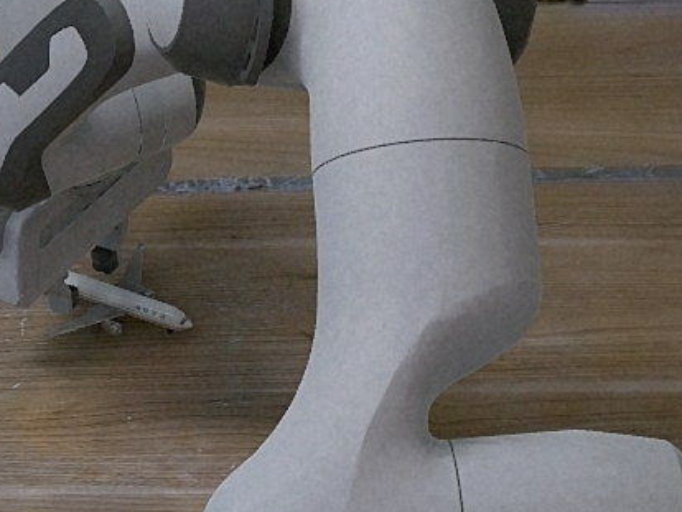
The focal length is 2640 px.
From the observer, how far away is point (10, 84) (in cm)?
167.4

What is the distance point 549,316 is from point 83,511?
0.39 metres

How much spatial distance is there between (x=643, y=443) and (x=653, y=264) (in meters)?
0.75

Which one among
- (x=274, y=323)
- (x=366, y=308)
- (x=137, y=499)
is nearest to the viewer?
(x=366, y=308)

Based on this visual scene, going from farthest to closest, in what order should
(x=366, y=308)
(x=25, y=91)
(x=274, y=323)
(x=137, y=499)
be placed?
(x=274, y=323) > (x=137, y=499) > (x=25, y=91) > (x=366, y=308)

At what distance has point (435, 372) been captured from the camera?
1271 mm

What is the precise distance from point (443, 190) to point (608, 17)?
1.05 meters

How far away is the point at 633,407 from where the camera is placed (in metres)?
1.89

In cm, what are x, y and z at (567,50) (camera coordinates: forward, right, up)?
(225.8, 19.4, 17.6)

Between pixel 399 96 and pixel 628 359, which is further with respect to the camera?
pixel 628 359

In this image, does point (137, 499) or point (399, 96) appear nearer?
point (399, 96)

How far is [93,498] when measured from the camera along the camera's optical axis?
182.8 centimetres

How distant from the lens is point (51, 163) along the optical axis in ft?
5.65

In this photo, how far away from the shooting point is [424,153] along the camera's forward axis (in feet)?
4.20

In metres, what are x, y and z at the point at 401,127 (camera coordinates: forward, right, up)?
(1.284, 0.029, 0.063)

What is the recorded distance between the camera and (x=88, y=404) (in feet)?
6.26

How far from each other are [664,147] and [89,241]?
498 mm

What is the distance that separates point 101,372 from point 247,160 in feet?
0.93

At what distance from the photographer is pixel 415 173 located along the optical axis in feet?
4.19

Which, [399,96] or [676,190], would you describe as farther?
[676,190]

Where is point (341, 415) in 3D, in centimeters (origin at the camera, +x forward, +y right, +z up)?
(125.8, 0.0, -7.6)

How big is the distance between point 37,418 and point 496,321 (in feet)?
2.26

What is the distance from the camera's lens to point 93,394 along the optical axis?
6.287ft
